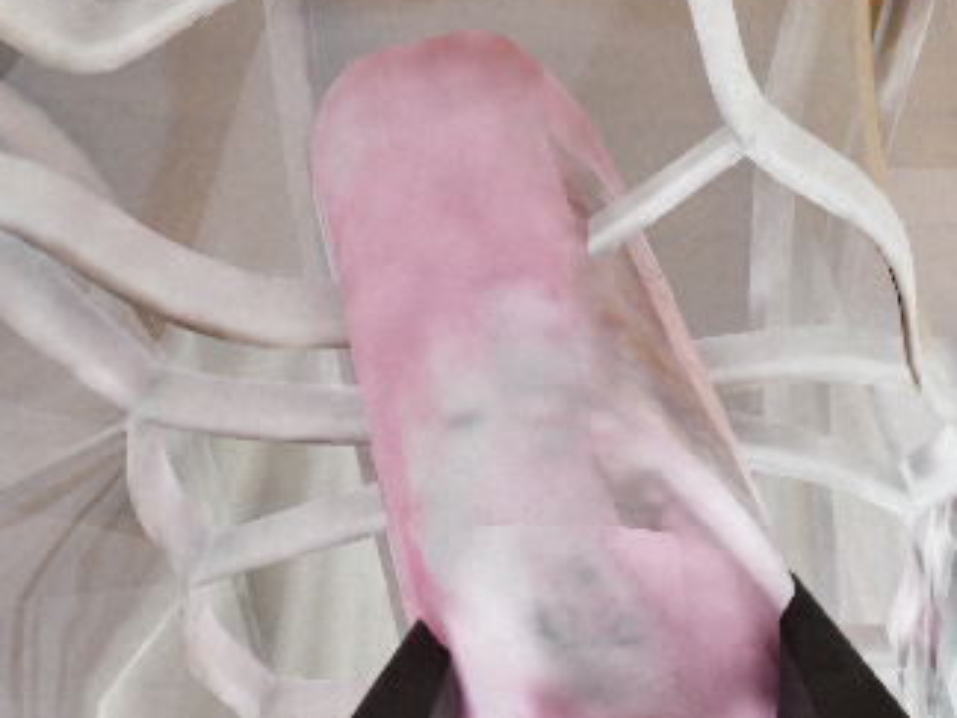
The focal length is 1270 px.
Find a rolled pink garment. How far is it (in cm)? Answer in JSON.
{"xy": [609, 624], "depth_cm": 10.7}
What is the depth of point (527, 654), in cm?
10.8
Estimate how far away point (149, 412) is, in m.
0.143
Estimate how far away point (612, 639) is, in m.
0.107
